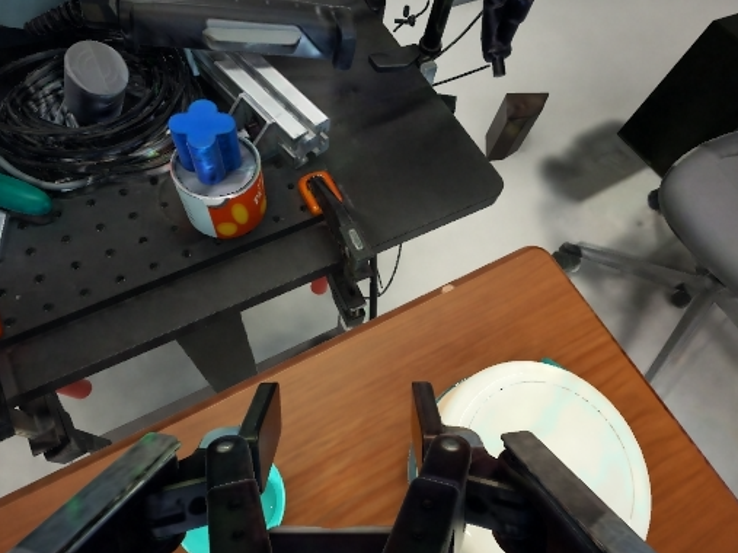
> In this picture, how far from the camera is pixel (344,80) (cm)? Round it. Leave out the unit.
49
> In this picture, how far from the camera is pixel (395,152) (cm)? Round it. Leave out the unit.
46
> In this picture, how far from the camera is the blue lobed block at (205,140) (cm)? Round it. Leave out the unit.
31
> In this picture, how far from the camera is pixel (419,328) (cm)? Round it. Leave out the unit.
33
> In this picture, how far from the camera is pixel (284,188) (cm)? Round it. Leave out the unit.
41
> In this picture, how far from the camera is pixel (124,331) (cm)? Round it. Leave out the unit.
35
